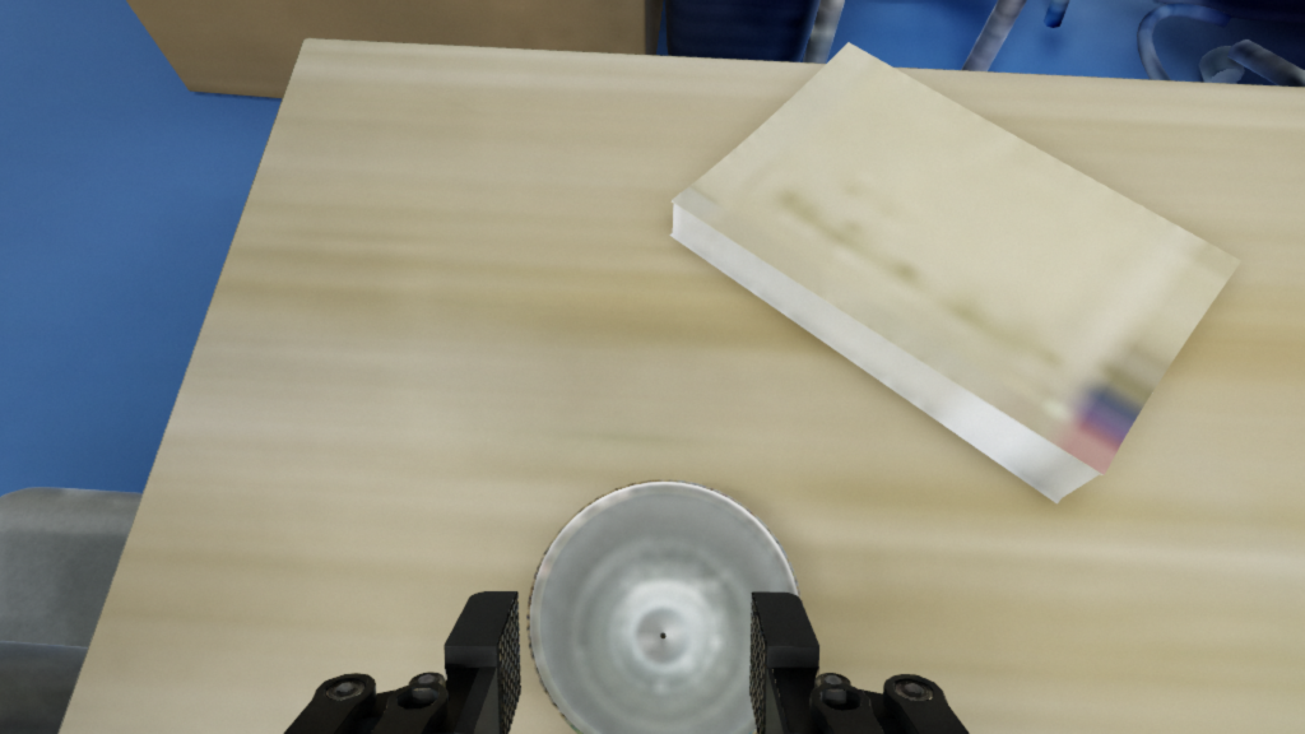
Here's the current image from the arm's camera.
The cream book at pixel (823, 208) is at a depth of 337 millimeters.
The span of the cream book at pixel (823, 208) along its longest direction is 189 millimeters.
